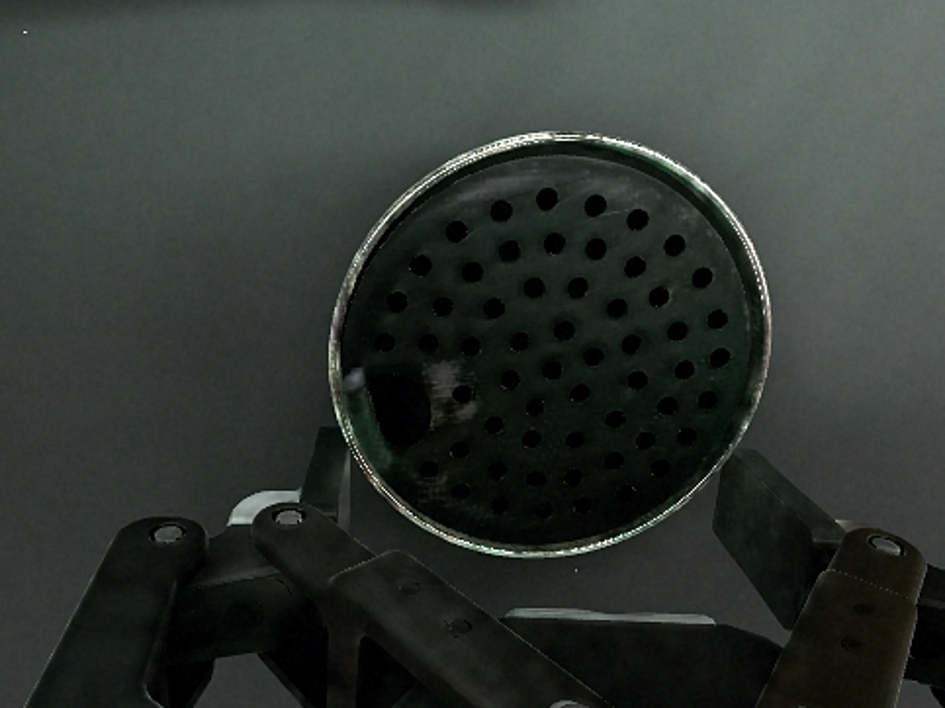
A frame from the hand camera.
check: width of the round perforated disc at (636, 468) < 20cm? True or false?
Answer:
True.
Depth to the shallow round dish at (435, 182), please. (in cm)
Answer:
12.6cm.
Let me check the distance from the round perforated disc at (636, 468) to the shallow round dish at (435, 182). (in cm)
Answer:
7.4cm.
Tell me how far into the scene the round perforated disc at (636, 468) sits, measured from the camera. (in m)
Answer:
0.149m.
